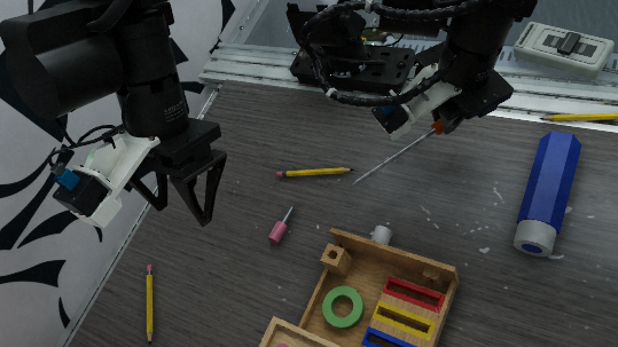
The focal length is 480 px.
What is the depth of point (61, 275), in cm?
75.2
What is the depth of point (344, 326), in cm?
56.0
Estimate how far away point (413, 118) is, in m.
0.522
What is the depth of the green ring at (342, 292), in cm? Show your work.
True span ≈ 5.1 cm
Edges: (343, 286), (343, 329)
Apparent span = 329 - 286 = 43 px
Distance from the camera = focal length × true span / apparent span = 480 × 5.1 / 43 = 56.9 cm
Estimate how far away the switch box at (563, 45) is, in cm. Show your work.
True span ≈ 5.2 cm
Edges: (557, 69), (568, 29)
Apparent span = √((568 - 557)² + (69 - 29)²) = 41 px
Distance from the camera = focal length × true span / apparent span = 480 × 5.2 / 41 = 60.9 cm
